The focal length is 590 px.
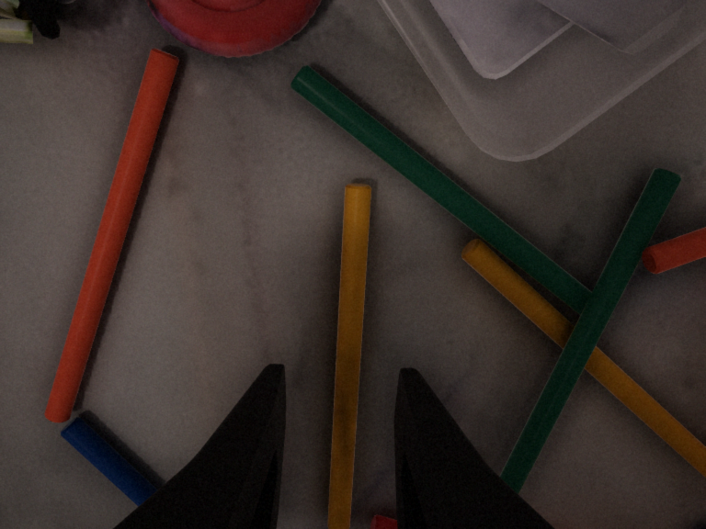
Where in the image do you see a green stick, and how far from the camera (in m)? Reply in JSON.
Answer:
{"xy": [555, 389], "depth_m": 0.114}

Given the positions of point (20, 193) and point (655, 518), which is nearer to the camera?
point (20, 193)

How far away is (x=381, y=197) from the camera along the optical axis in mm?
112

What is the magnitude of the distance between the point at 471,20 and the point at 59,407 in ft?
0.346

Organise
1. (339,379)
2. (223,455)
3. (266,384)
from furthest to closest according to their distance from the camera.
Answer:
(339,379) → (266,384) → (223,455)

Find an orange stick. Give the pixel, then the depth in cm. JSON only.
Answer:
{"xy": [103, 268], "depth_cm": 10.9}

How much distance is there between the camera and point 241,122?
0.353 ft

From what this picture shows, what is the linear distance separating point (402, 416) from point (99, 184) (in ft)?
0.227

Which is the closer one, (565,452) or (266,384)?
(266,384)

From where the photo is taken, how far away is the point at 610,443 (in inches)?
5.05

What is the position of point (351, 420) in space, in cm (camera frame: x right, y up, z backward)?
(0.0, -3.1, -12.0)

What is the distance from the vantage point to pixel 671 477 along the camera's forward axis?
0.431ft

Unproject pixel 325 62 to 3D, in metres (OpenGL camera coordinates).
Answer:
(-0.005, 0.036, -0.105)

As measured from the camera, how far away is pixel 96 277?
0.359 feet

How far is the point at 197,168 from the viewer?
11.0 centimetres

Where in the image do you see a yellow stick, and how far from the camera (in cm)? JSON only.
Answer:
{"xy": [358, 257], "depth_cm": 11.0}

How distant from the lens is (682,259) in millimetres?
103

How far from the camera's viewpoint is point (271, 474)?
0.322 feet

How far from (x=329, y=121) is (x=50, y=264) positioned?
0.060 metres

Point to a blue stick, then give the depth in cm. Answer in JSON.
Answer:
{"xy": [99, 458], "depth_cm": 12.0}

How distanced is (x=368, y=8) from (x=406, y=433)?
72 mm
